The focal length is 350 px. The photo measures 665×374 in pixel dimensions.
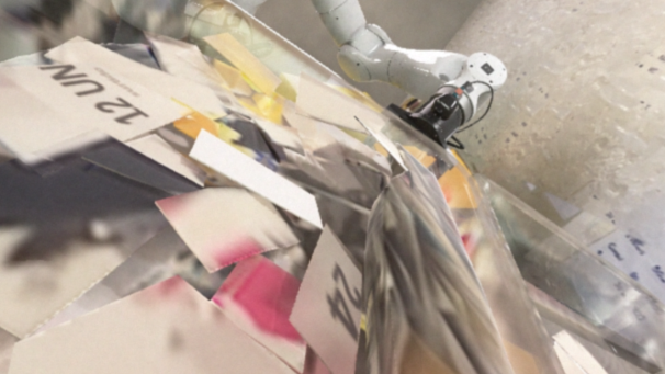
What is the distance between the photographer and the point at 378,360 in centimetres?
8.1

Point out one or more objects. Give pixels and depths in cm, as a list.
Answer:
- white paper label (284, 190): 11.7 cm

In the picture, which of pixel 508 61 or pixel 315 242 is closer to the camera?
pixel 315 242

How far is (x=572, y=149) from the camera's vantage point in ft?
3.130

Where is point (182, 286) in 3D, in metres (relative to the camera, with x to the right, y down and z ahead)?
(-0.028, 0.018, 0.065)

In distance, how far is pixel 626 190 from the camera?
770 millimetres

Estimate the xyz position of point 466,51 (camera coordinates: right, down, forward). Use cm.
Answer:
(79.5, -80.3, 203.6)

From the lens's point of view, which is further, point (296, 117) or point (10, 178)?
point (296, 117)

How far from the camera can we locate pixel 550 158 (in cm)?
100.8

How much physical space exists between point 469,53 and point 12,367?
225.5 centimetres

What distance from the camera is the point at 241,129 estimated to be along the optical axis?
5.67 inches

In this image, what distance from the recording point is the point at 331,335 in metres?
0.073

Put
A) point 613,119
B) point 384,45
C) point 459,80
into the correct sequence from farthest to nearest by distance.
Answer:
1. point 613,119
2. point 384,45
3. point 459,80

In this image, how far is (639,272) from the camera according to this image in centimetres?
67.6

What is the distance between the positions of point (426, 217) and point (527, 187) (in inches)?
41.70

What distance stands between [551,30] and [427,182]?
155.0cm

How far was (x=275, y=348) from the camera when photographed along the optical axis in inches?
2.57

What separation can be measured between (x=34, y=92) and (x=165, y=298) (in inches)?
2.44
